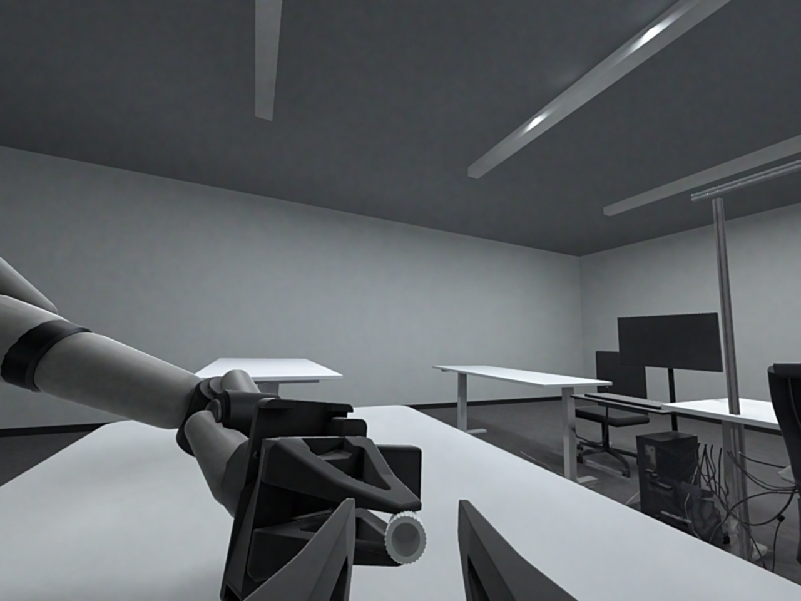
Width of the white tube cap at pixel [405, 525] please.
16 millimetres.
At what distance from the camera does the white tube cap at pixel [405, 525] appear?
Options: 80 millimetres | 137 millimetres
137 millimetres
